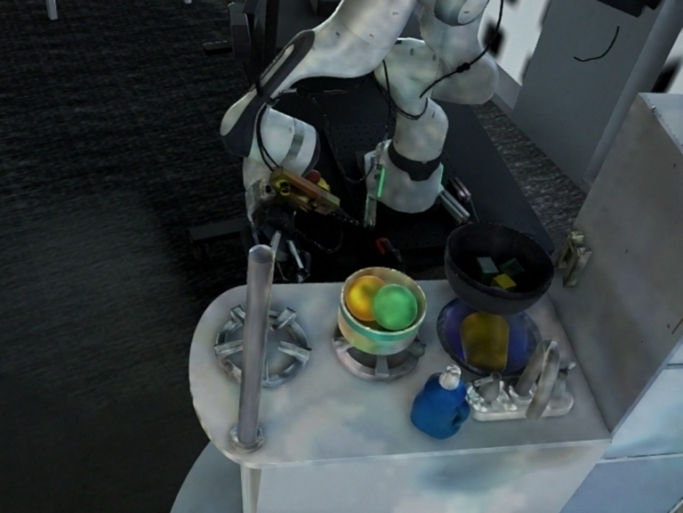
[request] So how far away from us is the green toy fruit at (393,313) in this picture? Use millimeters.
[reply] The depth is 1020 mm.
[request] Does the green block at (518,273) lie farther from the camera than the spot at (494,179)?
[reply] no
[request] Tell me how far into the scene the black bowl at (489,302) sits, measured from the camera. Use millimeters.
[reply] Its depth is about 1122 mm.
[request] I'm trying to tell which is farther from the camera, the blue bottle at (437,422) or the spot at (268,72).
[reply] My answer is the spot at (268,72).
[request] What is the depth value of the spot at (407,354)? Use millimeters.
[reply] I'd say 1115 mm.
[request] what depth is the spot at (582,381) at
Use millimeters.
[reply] I'd estimate 1124 mm.
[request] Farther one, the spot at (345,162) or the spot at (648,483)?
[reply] The spot at (345,162), by depth.
